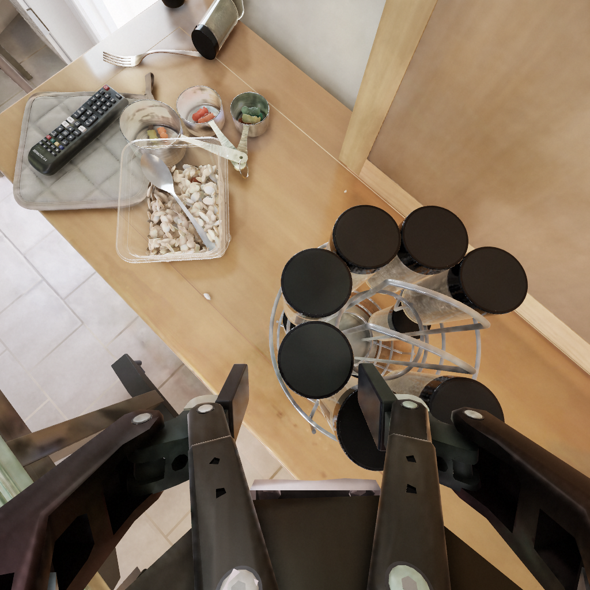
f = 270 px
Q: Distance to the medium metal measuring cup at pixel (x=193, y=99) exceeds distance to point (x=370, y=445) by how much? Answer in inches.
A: 11.7 in.
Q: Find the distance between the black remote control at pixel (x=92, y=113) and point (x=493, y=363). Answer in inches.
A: That's roughly 28.0 in.
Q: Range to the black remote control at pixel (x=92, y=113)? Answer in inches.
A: 16.1 in from the camera.
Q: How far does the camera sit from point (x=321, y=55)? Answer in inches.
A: The depth is 18.1 in.
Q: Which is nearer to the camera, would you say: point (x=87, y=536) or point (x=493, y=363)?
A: Point (x=87, y=536) is closest.
